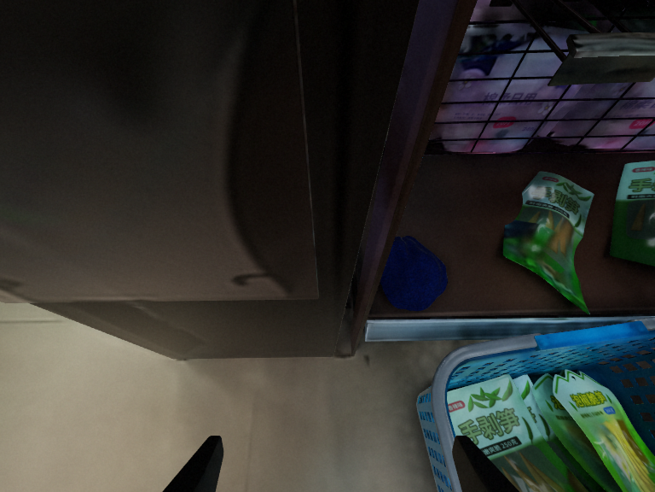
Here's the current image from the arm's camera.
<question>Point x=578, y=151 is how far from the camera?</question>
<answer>I'd say 55.2 centimeters.</answer>
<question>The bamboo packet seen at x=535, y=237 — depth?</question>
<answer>About 44.4 centimeters.</answer>
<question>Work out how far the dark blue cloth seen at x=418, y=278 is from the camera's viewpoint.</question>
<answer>Depth: 41.0 centimeters.</answer>
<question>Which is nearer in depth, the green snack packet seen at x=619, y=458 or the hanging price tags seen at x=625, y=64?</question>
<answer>Should be the hanging price tags.</answer>
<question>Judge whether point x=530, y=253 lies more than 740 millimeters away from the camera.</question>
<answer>nope</answer>
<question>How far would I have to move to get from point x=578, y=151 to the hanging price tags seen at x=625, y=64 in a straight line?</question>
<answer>About 43.0 centimeters apart.</answer>
